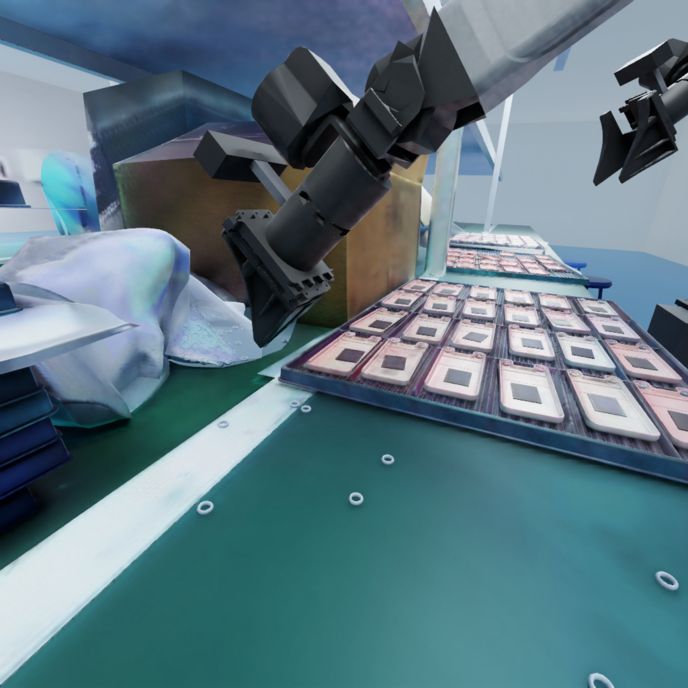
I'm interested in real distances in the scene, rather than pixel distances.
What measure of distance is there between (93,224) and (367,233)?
3.128 feet

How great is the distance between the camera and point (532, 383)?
32.3 cm

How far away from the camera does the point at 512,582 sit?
165 millimetres

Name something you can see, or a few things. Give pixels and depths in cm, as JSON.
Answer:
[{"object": "flat pointed sheet", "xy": [66, 322], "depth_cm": 17.2}, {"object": "pink case", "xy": [354, 353], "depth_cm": 37.0}]

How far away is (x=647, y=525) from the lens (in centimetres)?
19.8

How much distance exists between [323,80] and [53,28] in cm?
92.6

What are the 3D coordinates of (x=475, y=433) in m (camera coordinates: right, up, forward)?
(0.097, -0.065, 0.273)

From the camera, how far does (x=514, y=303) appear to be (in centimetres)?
59.9

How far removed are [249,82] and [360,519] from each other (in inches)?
50.97

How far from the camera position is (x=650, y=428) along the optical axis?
0.862 feet

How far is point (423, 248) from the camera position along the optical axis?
1471mm

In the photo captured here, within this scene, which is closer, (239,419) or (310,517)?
(310,517)

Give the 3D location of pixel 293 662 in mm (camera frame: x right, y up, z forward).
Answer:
(-18, -114, 133)

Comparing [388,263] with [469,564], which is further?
[388,263]

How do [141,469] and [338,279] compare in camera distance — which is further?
[338,279]

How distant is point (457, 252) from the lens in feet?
4.096

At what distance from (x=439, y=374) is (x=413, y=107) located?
0.680ft

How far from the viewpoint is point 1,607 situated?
14.5cm
